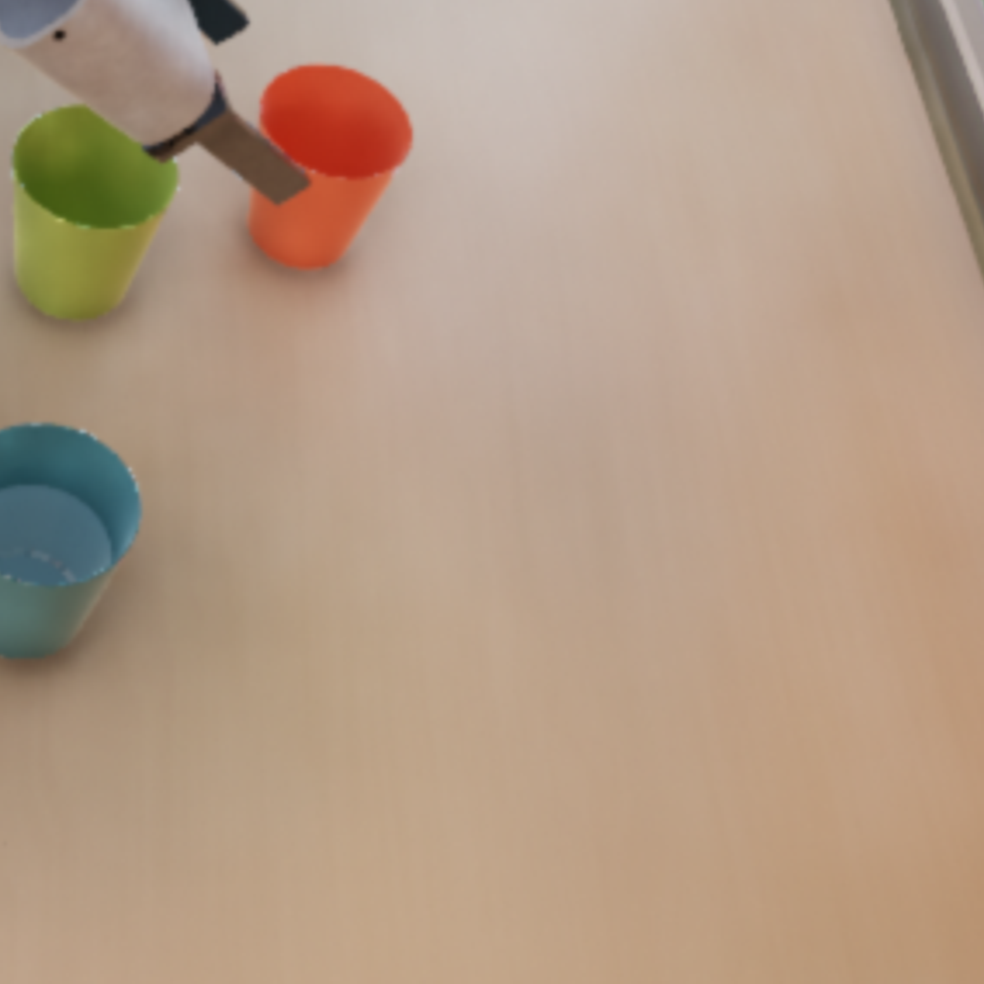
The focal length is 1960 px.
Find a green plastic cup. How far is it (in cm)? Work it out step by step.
Pixel: (60, 206)
Endpoints: (14, 183), (145, 249)
Size in the image = sqrt((145 - 14)^2 + (249 - 183)^2) = 147 px
Real size: about 6.8 cm
Depth = focal length * real size / size in the image = 1960 * 6.8 / 147 = 90.7 cm
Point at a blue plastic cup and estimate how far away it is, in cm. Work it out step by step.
Pixel: (36, 549)
Endpoints: (45, 423), (45, 658)
Size in the image = 658 - 423 = 235 px
Real size: about 9.9 cm
Depth = focal length * real size / size in the image = 1960 * 9.9 / 235 = 82.6 cm
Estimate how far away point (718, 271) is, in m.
1.06
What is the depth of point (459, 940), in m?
0.79
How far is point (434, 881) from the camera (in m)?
0.80
